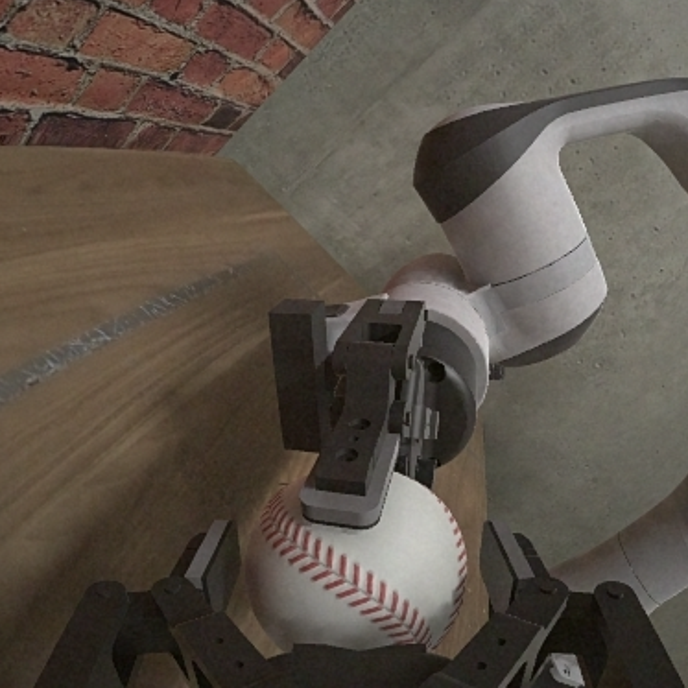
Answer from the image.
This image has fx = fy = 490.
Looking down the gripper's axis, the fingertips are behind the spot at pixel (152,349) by 23.3 centimetres.
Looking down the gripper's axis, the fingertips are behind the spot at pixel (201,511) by 14.0 centimetres.
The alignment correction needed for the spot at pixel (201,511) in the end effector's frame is 11.1 centimetres to the left and 7.4 centimetres down.
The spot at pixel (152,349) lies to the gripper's left.
